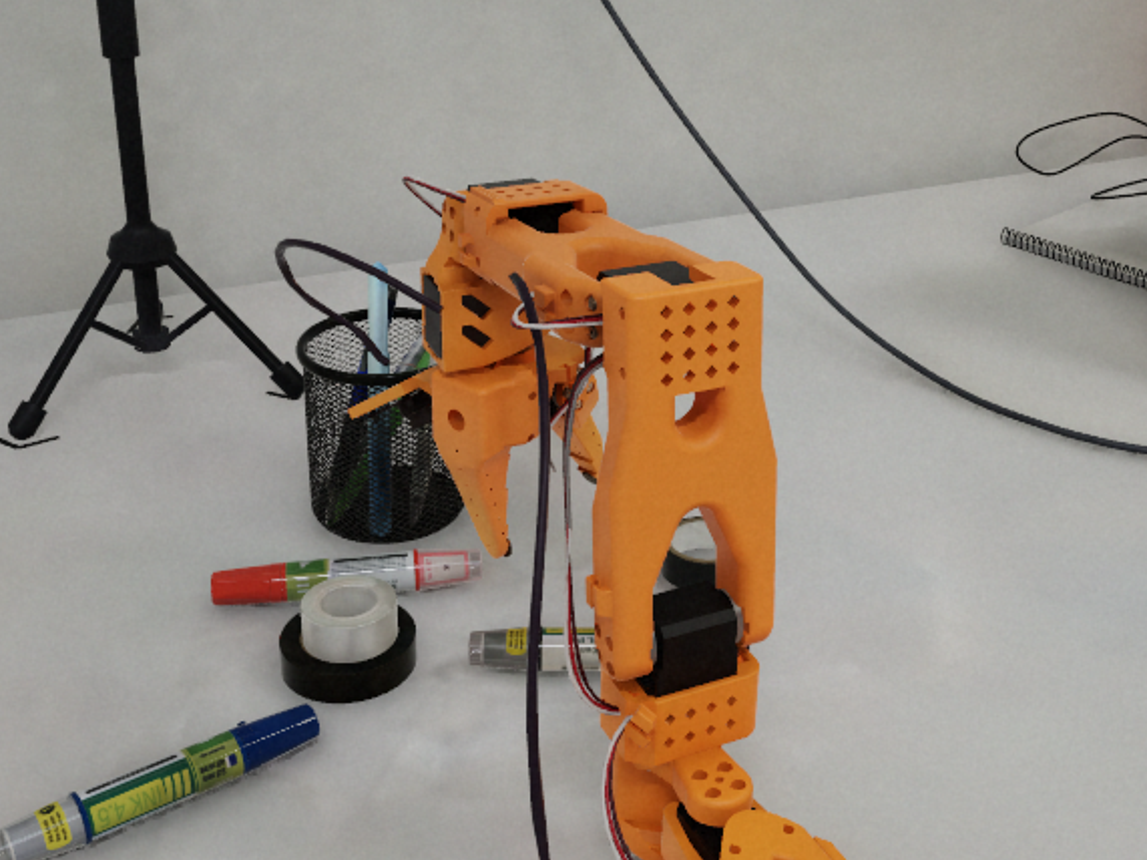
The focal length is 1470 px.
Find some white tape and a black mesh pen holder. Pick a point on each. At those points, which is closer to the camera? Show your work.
White tape: at (354, 635), depth ≈ 65.4 cm
Black mesh pen holder: at (436, 513), depth ≈ 78.4 cm
Compare the depths: 65.4 < 78.4
Closer to the camera: white tape
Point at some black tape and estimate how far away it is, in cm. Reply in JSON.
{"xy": [318, 676], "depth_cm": 65.2}
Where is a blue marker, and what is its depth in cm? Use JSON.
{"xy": [223, 752], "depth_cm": 59.9}
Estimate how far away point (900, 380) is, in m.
1.000
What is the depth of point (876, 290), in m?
1.150
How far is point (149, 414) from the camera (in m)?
0.901
